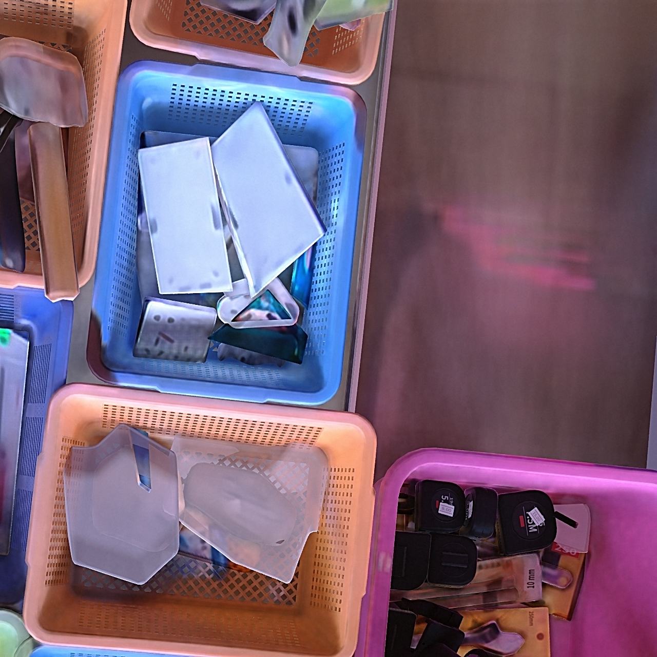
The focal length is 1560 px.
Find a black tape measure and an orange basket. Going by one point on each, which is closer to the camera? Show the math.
Black tape measure: pixel (439, 515), depth ≈ 213.5 cm
Orange basket: pixel (180, 616), depth ≈ 179.6 cm
Compare the depths: 179.6 < 213.5
Closer: orange basket
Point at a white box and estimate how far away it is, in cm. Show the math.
Location: (262, 230)
Edge pixels: (221, 134), (289, 264)
Apparent size = √((289 − 221)² + (264 − 134)²) = 147 px
Real size ≈ 17.0 cm
Distance from the camera = focal length × real size / apparent size = 1560 × 17.0 / 147 = 180.4 cm
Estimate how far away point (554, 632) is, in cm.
219.5
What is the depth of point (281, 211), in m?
1.80
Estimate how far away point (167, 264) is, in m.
1.78
